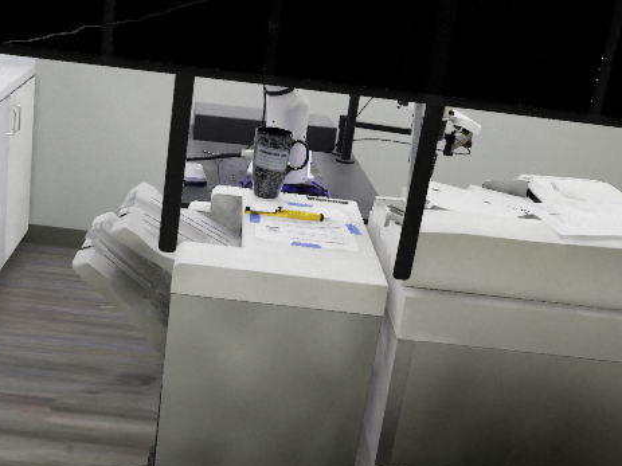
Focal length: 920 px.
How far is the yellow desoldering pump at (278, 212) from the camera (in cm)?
203.0
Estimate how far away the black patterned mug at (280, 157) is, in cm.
217.2
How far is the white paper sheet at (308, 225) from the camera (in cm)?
201.2
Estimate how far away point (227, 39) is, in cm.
137.2
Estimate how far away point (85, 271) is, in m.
1.850
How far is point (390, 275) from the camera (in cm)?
179.6
